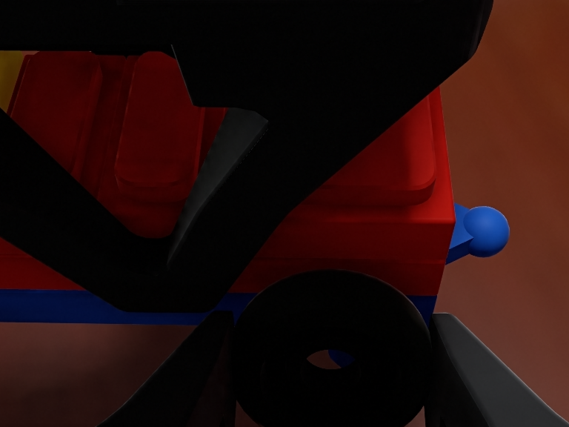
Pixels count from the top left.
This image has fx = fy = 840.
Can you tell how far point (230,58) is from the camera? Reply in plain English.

2.2 inches, roughly.

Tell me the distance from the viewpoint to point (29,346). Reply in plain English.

Depth: 9.4 inches.

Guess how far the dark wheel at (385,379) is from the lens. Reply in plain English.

4.5 inches, roughly.

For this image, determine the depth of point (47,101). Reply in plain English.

Looks like 4.6 inches.

